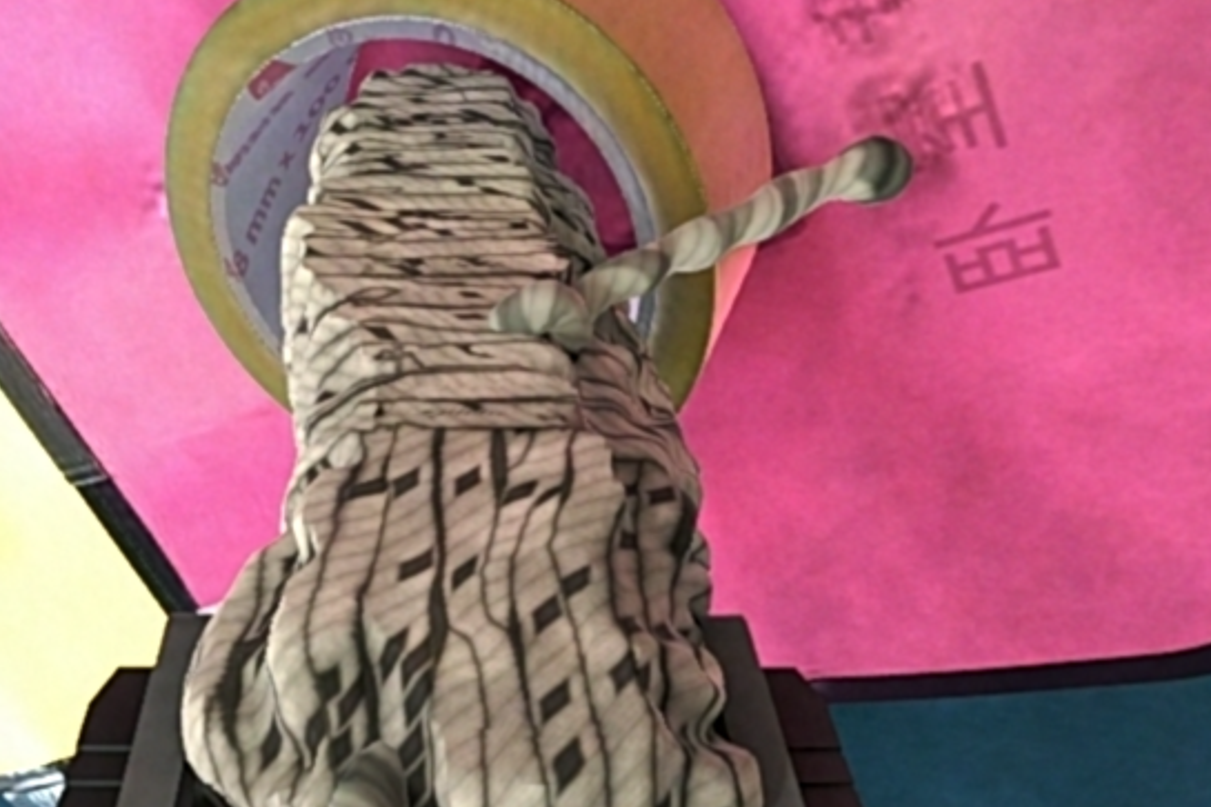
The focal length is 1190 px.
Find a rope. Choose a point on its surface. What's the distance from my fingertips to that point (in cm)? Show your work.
Where the fingertips would meet: pixel (456, 698), depth ≈ 12.9 cm
Rope: pixel (423, 799), depth ≈ 9.6 cm
Ahead = object depth - fingertip depth = 9.6 - 12.9 = -3.3 cm
Right of the fingertips ≈ -0.3 cm
Down from the fingertips ≈ 0.1 cm
Distance = √(ahead² + right² + down²) = √((-3.3)² + (-0.3)² + 0.1²) = 3.3 cm
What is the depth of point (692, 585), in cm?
12.2
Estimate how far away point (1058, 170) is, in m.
0.203
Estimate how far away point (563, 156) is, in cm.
23.6
